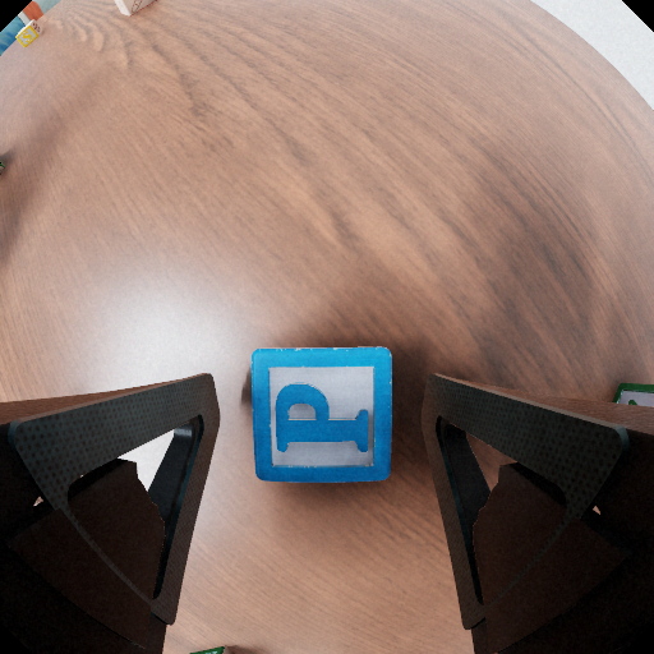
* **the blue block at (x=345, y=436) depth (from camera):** 6.2 cm.
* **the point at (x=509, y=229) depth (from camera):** 9.8 cm.
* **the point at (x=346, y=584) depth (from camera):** 8.6 cm.
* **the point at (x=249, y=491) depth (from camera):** 9.0 cm.
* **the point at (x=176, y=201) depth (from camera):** 9.9 cm.
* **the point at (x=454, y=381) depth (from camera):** 6.0 cm.
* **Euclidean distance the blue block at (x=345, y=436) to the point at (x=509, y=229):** 9.6 cm.
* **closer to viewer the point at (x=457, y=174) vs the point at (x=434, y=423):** The point at (x=434, y=423).
